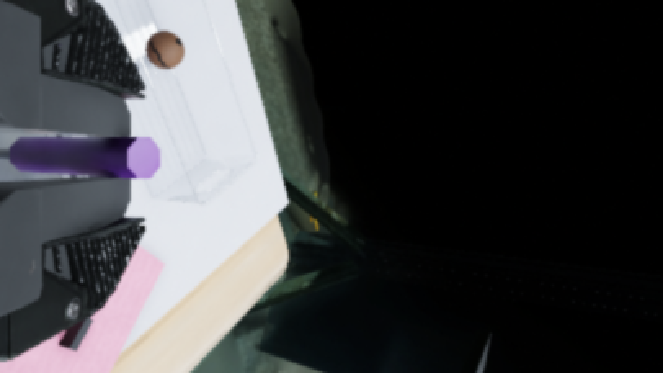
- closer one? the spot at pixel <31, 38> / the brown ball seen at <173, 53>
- The spot at pixel <31, 38>, I think.
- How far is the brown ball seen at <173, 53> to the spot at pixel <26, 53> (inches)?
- About 16.3 in.
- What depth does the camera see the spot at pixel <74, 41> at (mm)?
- It's roughly 142 mm from the lens.
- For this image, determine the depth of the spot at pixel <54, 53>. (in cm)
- It's roughly 13.3 cm from the lens.
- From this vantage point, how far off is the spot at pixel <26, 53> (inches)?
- 4.8 in, roughly.
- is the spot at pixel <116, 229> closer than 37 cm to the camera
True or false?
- true
